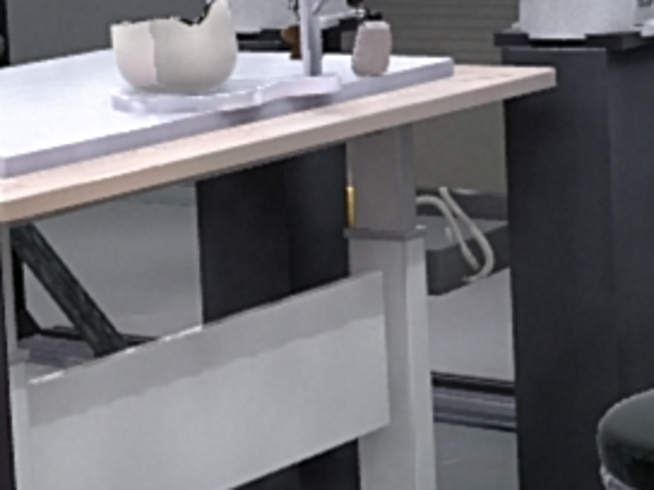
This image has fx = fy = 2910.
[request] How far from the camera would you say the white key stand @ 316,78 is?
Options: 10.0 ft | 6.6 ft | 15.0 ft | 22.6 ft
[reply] 10.0 ft
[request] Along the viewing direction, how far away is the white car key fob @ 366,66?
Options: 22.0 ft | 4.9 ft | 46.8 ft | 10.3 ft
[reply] 10.3 ft
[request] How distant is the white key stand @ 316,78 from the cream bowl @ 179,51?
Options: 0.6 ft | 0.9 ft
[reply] 0.6 ft
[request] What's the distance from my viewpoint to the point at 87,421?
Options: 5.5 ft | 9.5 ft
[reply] 9.5 ft
